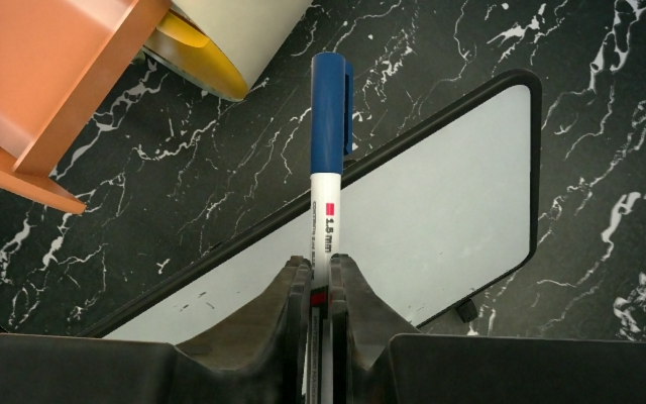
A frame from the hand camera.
How far back from the lens is the blue marker cap? Round it.

about 6 inches

